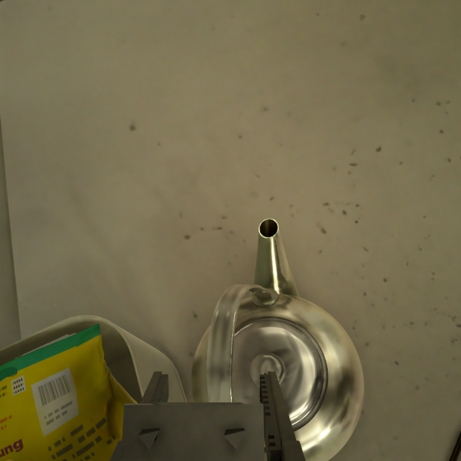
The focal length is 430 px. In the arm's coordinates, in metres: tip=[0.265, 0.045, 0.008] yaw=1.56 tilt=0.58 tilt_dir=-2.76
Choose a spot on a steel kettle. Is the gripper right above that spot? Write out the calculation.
Steel kettle: at (276, 277)
Going straight down, the gripper lands at: (227, 386)
Offset right in the picture ≈ 0.015 m
Offset up in the picture ≈ 0.079 m
Picture right, in the arm's axes = (cos(yaw), sin(yaw)) = (cos(1.56), sin(1.56)) = (0.011, 1.000)
Picture up, in the arm's axes = (-sin(yaw), cos(yaw)) = (-1.000, 0.011)
Move = offset right × picture right + offset up × picture up = 0.015 × (0.011, 1.000) + 0.079 × (-1.000, 0.011) = (-0.079, 0.016) m
Target = tip + move = (0.265, 0.045) + (-0.079, 0.016) = (0.186, 0.061) m
Distance to move = √((-0.079)² + 0.016²) = 0.081 m
Lined up (within 0.02 m)? 0.081 ≥ 0.02, so no
